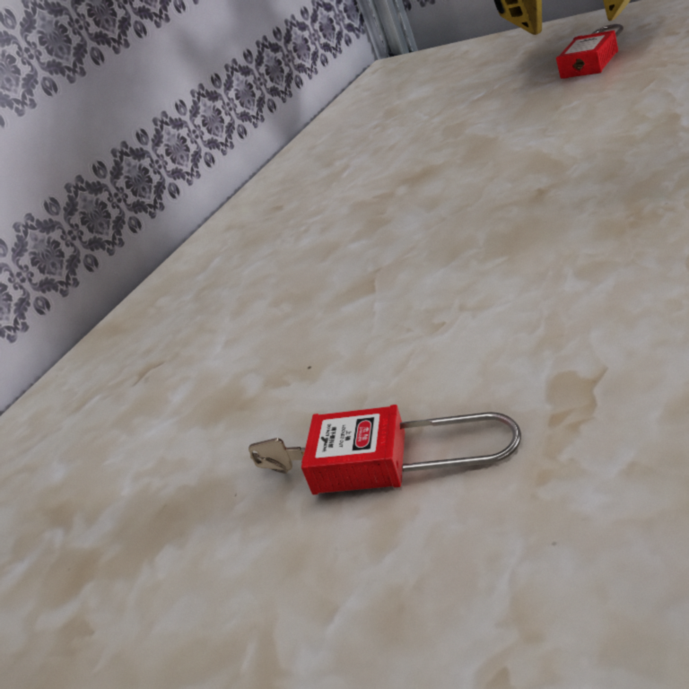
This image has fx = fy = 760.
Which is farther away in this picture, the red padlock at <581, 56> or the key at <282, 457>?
The red padlock
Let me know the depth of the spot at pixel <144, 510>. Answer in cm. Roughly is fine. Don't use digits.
Forty-two centimetres
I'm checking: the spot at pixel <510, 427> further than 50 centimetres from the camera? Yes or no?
No
